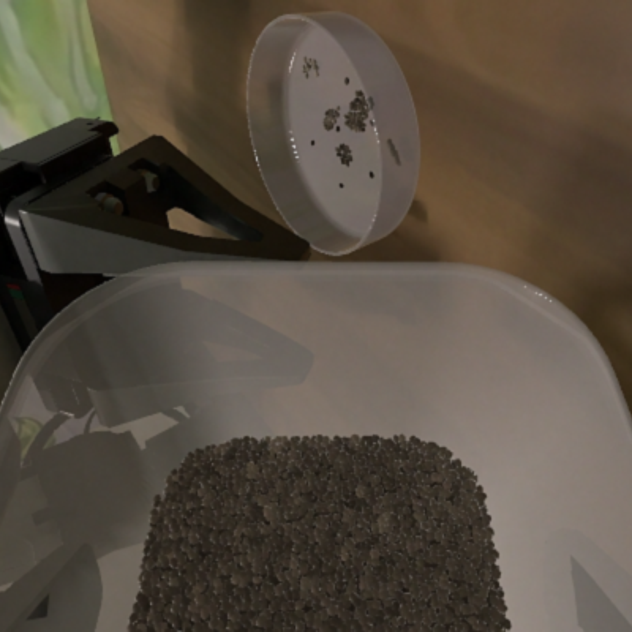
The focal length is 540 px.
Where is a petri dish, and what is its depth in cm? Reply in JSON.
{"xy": [282, 95], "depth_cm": 23.6}
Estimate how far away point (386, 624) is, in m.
0.109
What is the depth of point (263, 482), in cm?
12.5
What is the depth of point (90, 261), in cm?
16.2
